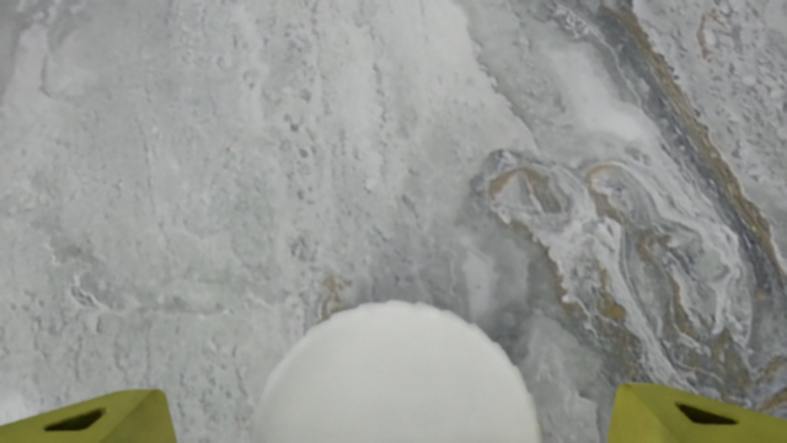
From the fingertips, the distance to the spot at 58,15 comes to 169 millimetres.
The remaining forward travel before the fingers are even with the spot at 648,172 is 100 millimetres.
Right now, the spot at 239,139 is 115 millimetres from the gripper tips.
To line the gripper up with the spot at 648,172, it needs to move 71 millimetres to the right.
